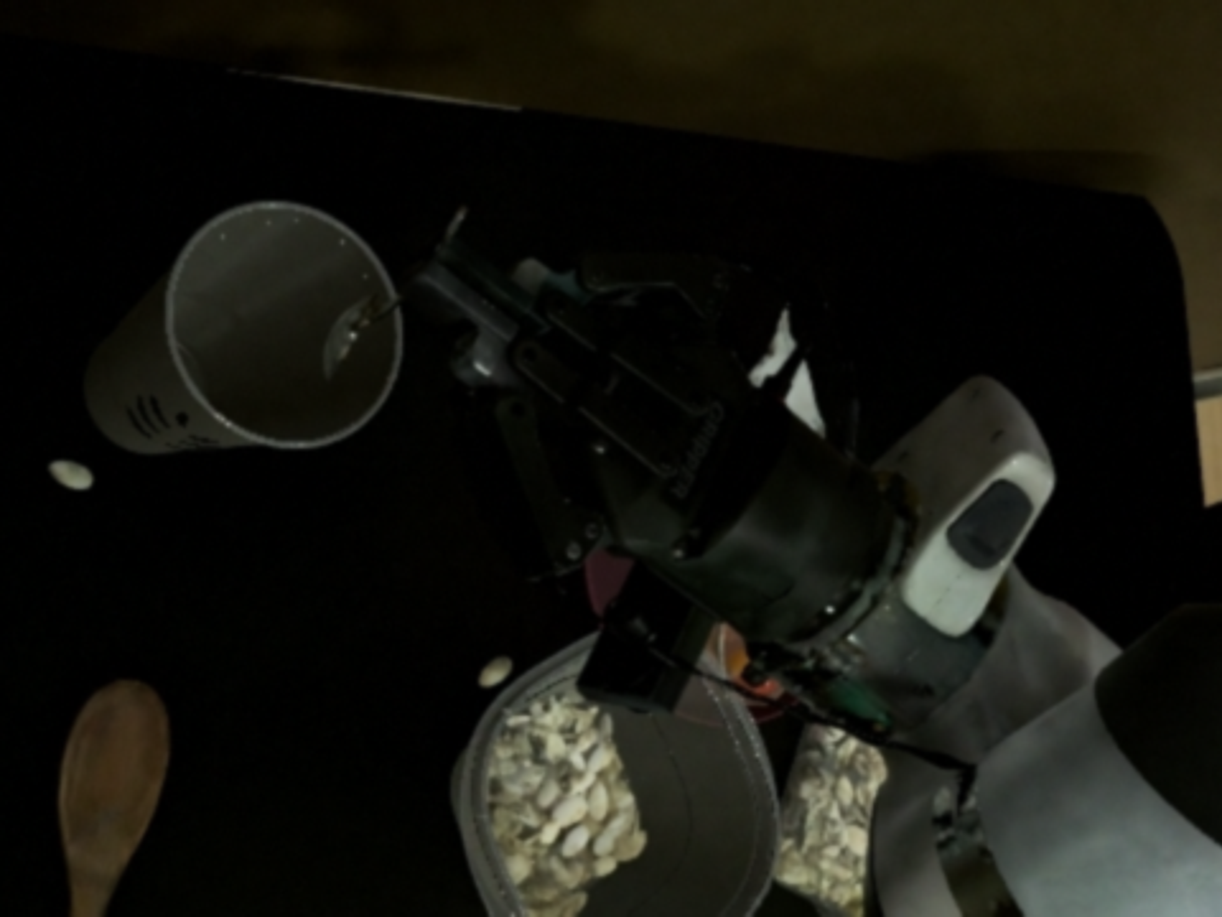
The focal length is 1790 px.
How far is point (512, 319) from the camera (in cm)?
58.9
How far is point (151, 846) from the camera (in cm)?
81.4
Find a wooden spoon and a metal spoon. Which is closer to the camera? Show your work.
Wooden spoon: pixel (128, 717), depth: about 80.7 cm
Metal spoon: pixel (334, 357), depth: about 64.8 cm
Comparison: 64.8 < 80.7
Closer to the camera: metal spoon
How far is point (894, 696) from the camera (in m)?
0.615
